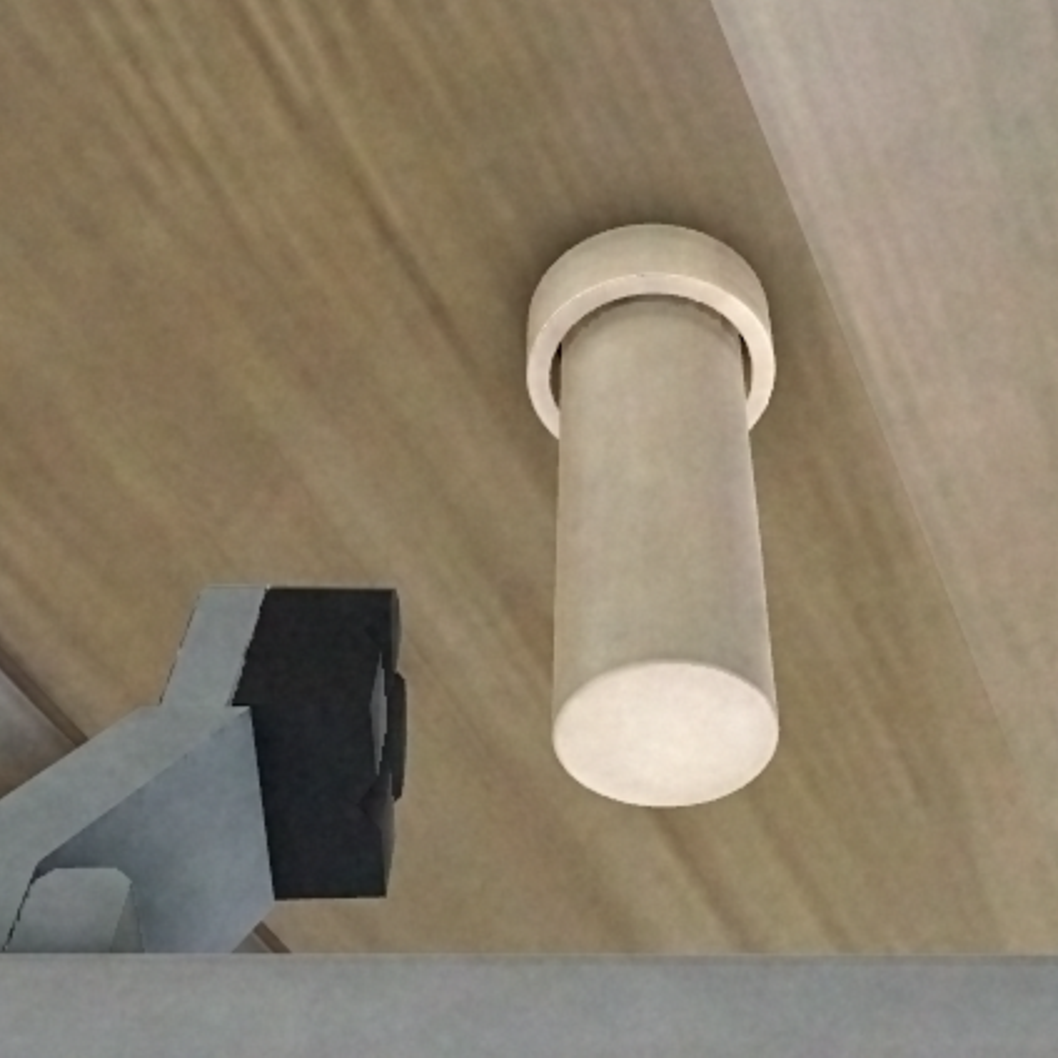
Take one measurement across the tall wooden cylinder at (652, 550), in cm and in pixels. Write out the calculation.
Real size ~ 2.8 cm
Edge pixels: (556, 550), (760, 550)
Apparent size = 760 - 556 = 204 px
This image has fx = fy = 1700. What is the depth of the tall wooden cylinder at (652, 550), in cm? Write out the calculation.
Distance = focal length * real size / apparent size = 1700 * 2.8 / 204 = 23.3 cm
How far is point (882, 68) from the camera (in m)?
0.255
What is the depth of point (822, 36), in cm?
25.2
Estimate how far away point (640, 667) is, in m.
0.211
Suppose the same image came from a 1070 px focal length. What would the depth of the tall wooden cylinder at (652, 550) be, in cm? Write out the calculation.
Distance = focal length * real size / apparent size = 1070 * 2.8 / 204 = 14.7 cm
